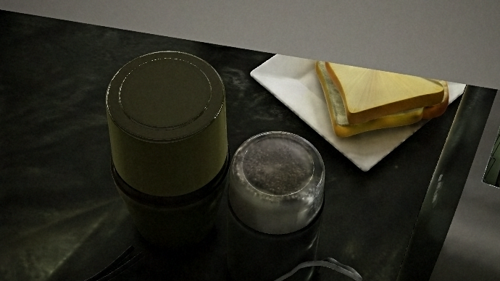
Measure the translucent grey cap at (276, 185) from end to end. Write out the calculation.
True size ≈ 9.0 cm
Endpoints: (276, 131), (276, 233)
Size in the image = 233 − 131 = 102 px
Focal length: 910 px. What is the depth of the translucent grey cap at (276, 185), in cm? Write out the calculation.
Depth = focal length × true size / size in the image = 910 × 9.0 / 102 = 80.3 cm
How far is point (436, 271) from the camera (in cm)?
79.7
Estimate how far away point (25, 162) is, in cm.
97.2
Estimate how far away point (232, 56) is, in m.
1.066
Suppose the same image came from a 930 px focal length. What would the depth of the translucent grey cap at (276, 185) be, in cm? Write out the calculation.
Depth = focal length × true size / size in the image = 930 × 9.0 / 102 = 82.1 cm
